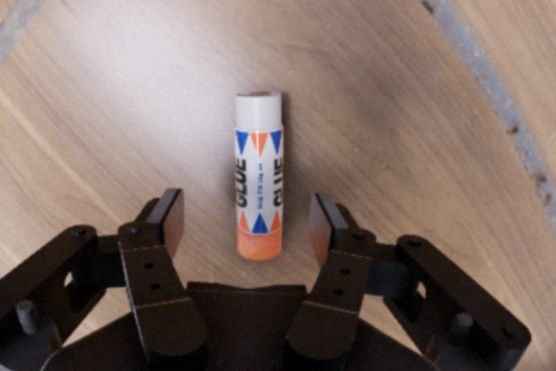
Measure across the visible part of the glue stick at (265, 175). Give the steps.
True size ≈ 2.5 cm
Edges: (236, 175), (282, 175)
Apparent size = 282 - 236 = 46 px
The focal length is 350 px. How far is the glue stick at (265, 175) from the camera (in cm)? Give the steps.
Depth = focal length × true size / apparent size = 350 × 2.5 / 46 = 19.0 cm
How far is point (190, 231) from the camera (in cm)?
22.5
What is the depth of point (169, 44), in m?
0.196
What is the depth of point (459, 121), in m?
0.201
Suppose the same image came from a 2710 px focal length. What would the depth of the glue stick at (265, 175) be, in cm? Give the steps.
Depth = focal length × true size / apparent size = 2710 × 2.5 / 46 = 147.3 cm
